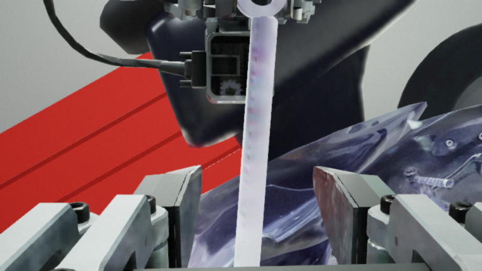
Fingertip proximity: the silver ring spanner @ (263, 69) or point (234, 50)? Format: JSON
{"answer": "silver ring spanner @ (263, 69)"}

To grab point (184, 5), do I steer left or right? Format: JSON
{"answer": "left"}

Quick sanity check: is point (268, 47) closer than 2 cm to the end effector tips? Format: JSON
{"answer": false}

How far does the hand need to go straight ahead to be even with point (184, 5), in cm? Format: JSON
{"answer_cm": 7.6}

